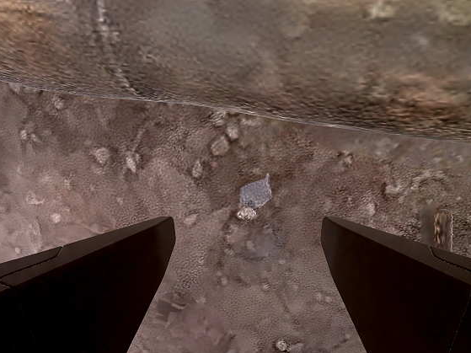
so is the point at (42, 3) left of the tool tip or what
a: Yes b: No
a
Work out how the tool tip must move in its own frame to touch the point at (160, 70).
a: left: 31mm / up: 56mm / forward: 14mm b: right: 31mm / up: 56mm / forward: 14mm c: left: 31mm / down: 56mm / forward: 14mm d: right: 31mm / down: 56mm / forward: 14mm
a
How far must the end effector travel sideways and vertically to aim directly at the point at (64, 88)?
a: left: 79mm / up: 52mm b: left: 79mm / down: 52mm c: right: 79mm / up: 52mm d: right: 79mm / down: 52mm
a
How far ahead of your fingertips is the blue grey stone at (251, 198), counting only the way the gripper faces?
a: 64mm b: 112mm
a
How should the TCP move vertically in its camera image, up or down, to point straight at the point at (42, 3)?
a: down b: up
b
